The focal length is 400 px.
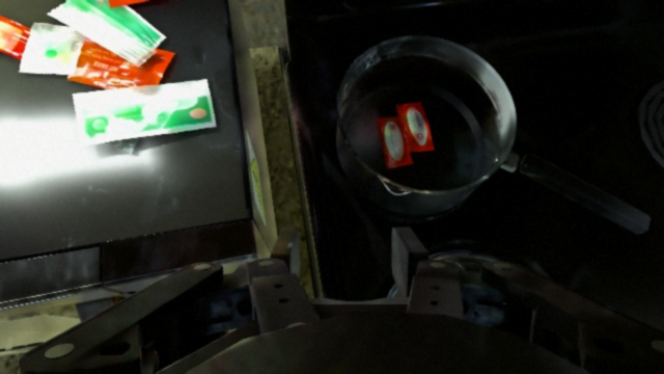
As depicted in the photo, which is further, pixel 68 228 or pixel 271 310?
pixel 68 228

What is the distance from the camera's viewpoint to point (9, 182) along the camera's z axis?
0.879ft

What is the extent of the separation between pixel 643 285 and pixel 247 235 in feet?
1.64

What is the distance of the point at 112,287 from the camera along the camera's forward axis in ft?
0.82

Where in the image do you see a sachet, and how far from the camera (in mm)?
(394, 158), 519 mm

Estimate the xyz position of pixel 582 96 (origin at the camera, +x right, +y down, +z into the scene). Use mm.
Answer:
(368, -133, 588)

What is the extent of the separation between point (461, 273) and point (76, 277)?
0.770ft

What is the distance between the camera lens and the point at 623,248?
50.5cm

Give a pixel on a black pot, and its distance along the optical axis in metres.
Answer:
(388,80), 0.555 metres

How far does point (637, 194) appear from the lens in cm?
53.3

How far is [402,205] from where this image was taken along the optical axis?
1.515ft

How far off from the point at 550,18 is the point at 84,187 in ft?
2.08

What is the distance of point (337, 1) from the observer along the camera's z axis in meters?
0.50

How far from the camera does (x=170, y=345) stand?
0.10 meters

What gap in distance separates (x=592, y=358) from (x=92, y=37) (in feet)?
1.18

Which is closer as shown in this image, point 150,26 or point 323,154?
point 150,26

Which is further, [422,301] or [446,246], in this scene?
[446,246]

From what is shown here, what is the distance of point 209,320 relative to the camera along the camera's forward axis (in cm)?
11.9

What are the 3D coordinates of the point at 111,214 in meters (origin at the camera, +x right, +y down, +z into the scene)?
(-0.144, 0.018, 0.263)
